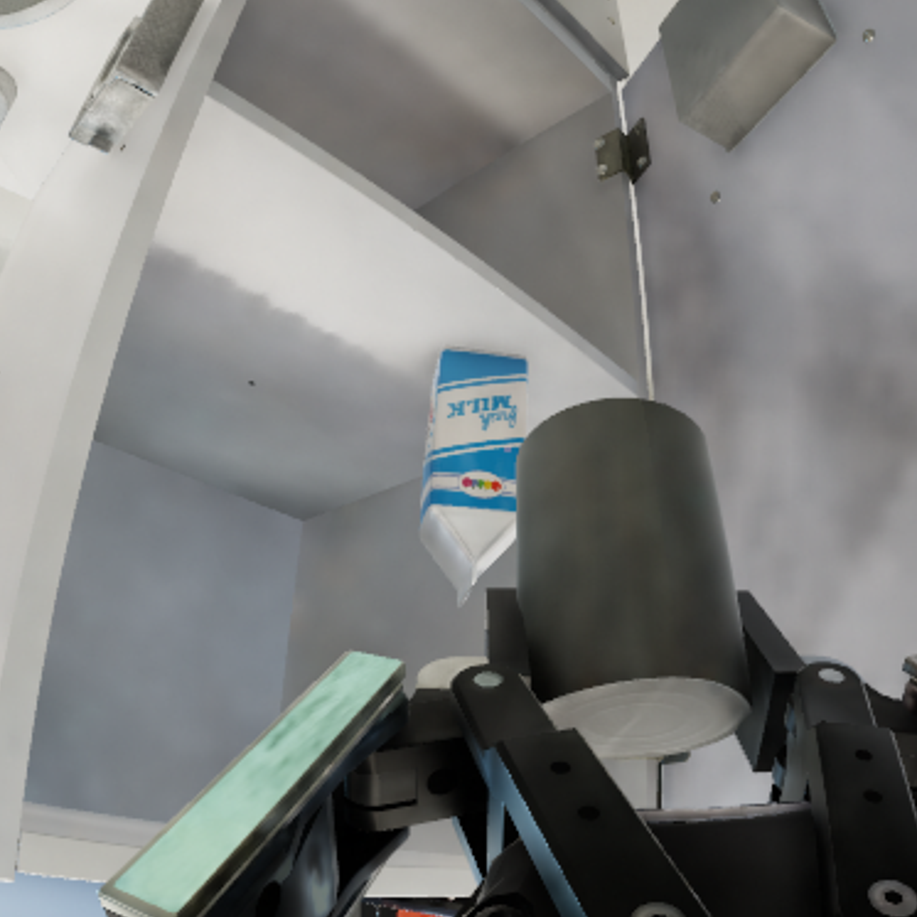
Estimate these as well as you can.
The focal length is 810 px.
Along the gripper's pointing direction, the milk carton seen at (465, 431) lies ahead of the fingertips by 17 cm.
To be in line with the milk carton seen at (465, 431), the fingertips should slide 3 cm to the left.
